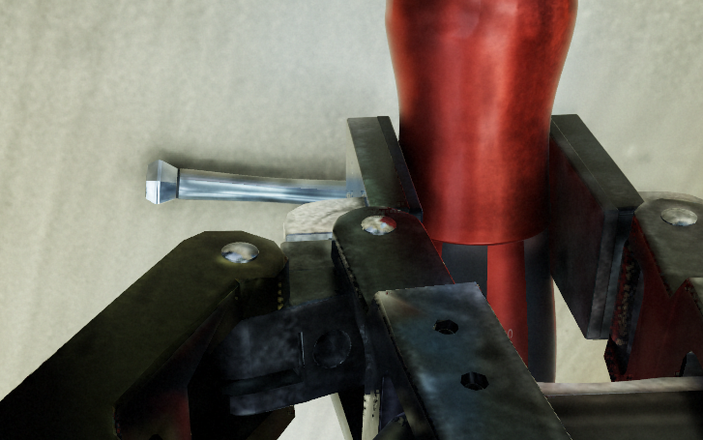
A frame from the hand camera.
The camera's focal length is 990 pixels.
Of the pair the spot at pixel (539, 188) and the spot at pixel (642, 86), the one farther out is the spot at pixel (642, 86).
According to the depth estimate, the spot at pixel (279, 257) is 12.1 cm from the camera.
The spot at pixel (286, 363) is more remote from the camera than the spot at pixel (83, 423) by 3.2 cm.
